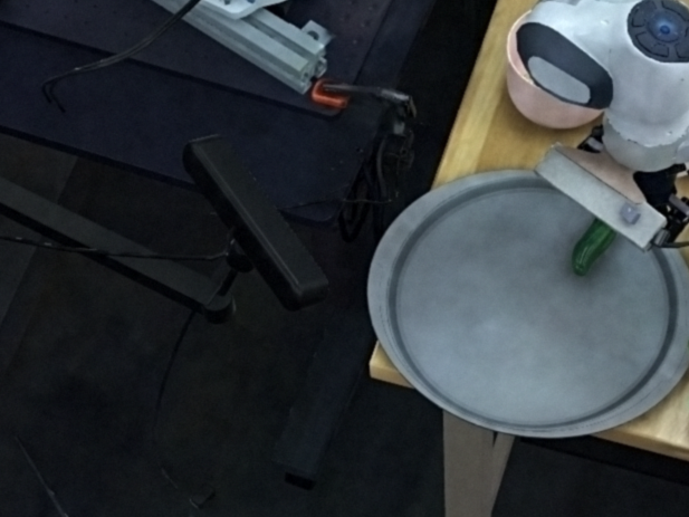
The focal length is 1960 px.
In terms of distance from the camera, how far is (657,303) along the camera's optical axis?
82.37 inches

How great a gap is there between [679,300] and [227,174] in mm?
704

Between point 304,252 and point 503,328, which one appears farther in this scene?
point 503,328

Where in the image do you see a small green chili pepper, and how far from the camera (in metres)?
(585, 251), 2.098 metres

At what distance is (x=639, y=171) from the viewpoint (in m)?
1.907

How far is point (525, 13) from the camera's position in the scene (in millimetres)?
2190

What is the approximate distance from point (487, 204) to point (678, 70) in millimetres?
441

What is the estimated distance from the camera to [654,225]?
6.115 ft

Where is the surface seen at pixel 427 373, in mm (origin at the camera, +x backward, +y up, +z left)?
(-2063, -121, -87)

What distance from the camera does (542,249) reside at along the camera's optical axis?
2.133 metres

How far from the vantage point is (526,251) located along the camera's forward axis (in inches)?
83.98

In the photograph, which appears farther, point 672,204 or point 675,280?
point 675,280

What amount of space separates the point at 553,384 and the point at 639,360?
95mm

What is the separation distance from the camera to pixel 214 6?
7.214ft

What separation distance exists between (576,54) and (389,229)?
41.0 centimetres

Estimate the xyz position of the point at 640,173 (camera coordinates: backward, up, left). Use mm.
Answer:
(-1913, 83, -289)

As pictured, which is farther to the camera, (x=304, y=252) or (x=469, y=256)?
(x=469, y=256)

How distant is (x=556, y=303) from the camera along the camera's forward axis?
2.098m
